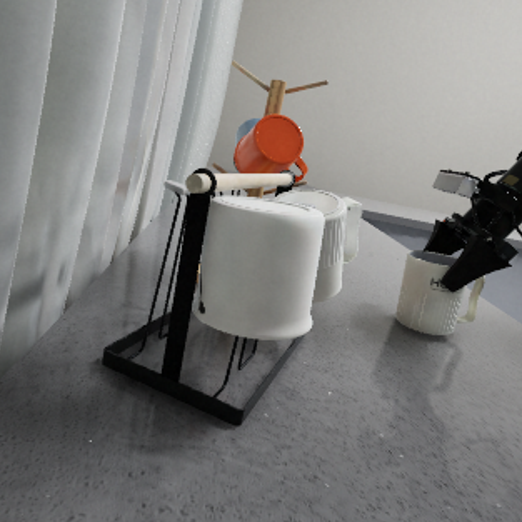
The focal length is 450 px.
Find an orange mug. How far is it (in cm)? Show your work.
Location: (264, 147)
Endpoints: (240, 140), (301, 151)
Size in the image = sqrt((301 - 240)**2 + (151 - 140)**2) = 62 px
Physical size ~ 7.8 cm
Distance = focal length * physical size / size in the image = 450 * 7.8 / 62 = 56.6 cm
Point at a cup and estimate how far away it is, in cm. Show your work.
Location: (417, 294)
Endpoints: (400, 286), (476, 302)
Size in the image = sqrt((476 - 400)**2 + (302 - 286)**2) = 78 px
Physical size ~ 10.8 cm
Distance = focal length * physical size / size in the image = 450 * 10.8 / 78 = 62.3 cm
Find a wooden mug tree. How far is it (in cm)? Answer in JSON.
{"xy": [277, 89], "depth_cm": 59.0}
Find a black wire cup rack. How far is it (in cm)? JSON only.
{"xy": [169, 381], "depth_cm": 35.5}
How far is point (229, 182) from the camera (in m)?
0.347
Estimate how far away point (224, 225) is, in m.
0.307
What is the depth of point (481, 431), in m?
0.395
